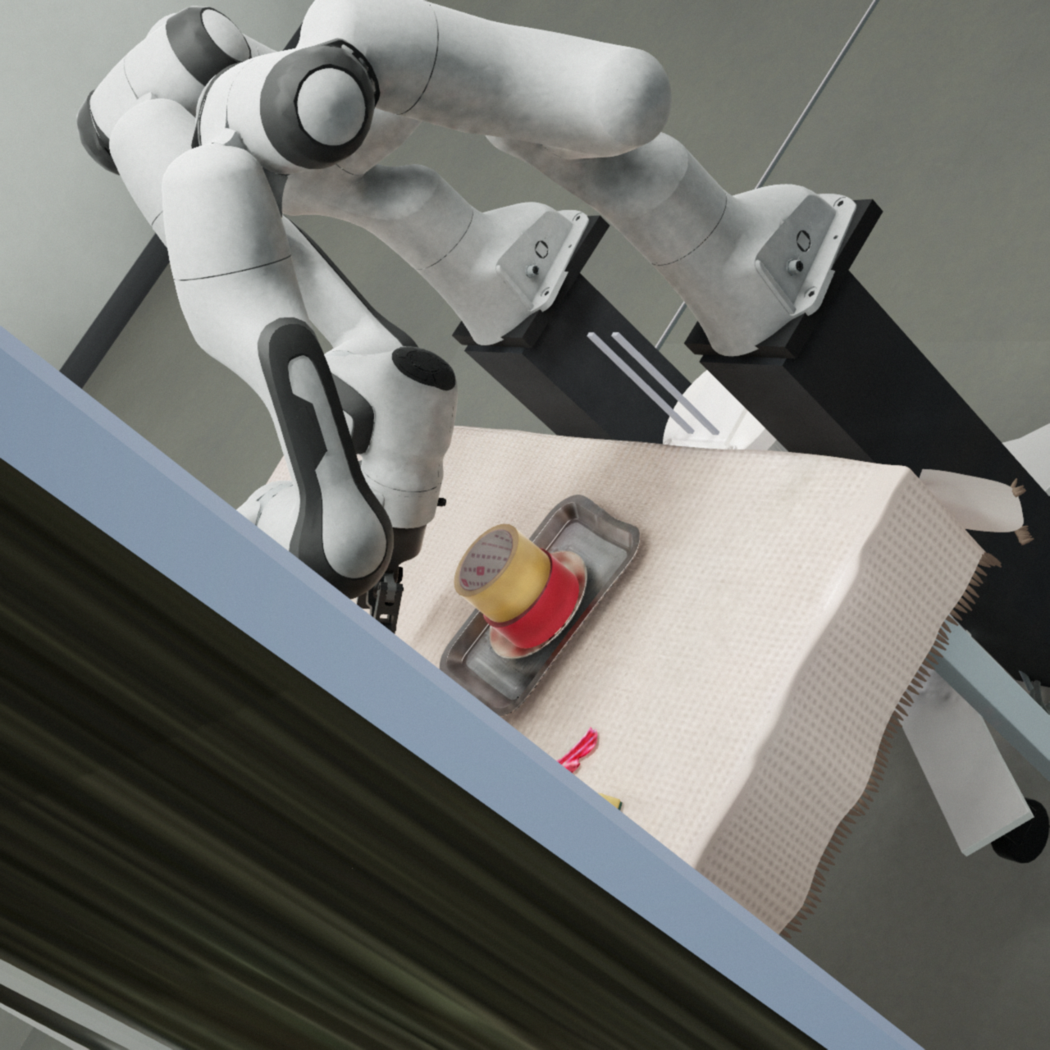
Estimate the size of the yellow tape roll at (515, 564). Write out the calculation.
True size: about 9.3 cm
Edges: (475, 607), (529, 539)
Size in pixels = sqrt((529 - 475)^2 + (607 - 539)^2) = 87 px
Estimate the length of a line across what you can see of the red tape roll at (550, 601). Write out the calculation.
True size: about 10.0 cm
Edges: (507, 638), (567, 568)
Size in pixels = sqrt((567 - 507)^2 + (638 - 568)^2) = 92 px
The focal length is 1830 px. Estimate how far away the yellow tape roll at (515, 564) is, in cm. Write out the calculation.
Distance = focal length * true size / size in pixels = 1830 * 9.3 / 87 = 195.6 cm
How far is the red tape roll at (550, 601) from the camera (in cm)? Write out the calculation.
Distance = focal length * true size / size in pixels = 1830 * 10.0 / 92 = 198.9 cm
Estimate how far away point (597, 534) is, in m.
2.022
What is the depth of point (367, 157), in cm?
224.6
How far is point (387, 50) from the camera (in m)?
1.694
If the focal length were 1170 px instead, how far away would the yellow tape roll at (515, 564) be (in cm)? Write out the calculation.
Distance = focal length * true size / size in pixels = 1170 * 9.3 / 87 = 125.1 cm
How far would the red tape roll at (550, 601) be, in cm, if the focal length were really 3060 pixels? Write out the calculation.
Distance = focal length * true size / size in pixels = 3060 * 10.0 / 92 = 332.6 cm
